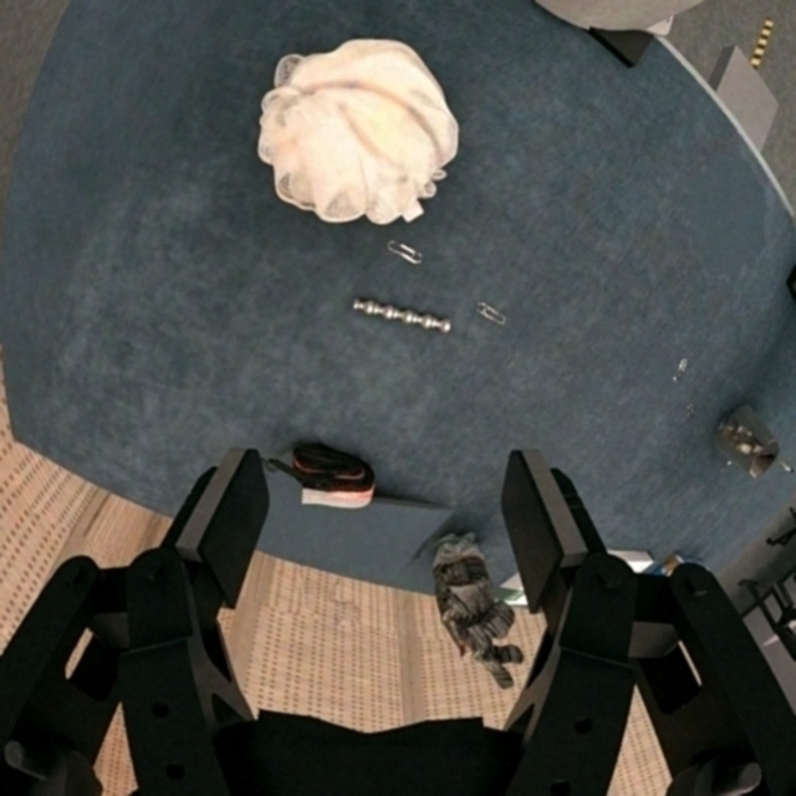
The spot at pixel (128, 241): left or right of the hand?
left
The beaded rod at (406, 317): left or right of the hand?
right
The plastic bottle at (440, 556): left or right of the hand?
right
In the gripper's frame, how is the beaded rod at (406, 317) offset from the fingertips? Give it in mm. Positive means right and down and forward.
10, 23, 220
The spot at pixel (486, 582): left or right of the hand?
right
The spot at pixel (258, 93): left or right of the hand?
left
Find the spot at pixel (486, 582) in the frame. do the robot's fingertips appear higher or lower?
higher
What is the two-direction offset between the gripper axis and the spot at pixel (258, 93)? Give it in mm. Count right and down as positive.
-100, -162
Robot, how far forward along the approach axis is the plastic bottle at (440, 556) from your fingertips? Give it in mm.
222
